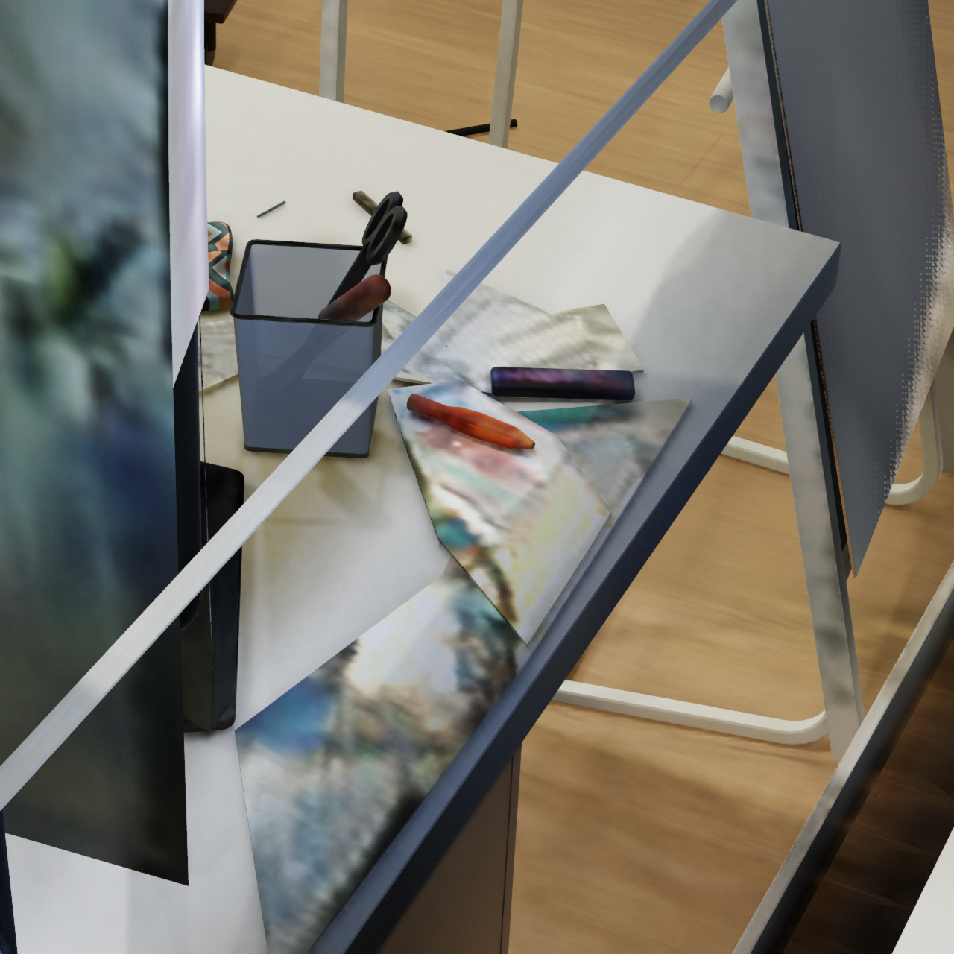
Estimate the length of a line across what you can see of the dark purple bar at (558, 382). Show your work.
Real size: about 8.3 cm
Endpoints: (490, 381), (634, 385)
Size in the image = sqrt((634 - 490)^2 + (385 - 381)^2) = 144 px
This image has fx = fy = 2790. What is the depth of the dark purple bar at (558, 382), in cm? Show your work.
Distance = focal length * real size / size in the image = 2790 * 8.3 / 144 = 160.8 cm
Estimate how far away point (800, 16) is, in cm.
214.4
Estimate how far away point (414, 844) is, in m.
1.308
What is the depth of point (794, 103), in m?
2.139
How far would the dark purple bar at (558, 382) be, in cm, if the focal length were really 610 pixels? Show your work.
Distance = focal length * real size / size in the image = 610 * 8.3 / 144 = 35.2 cm
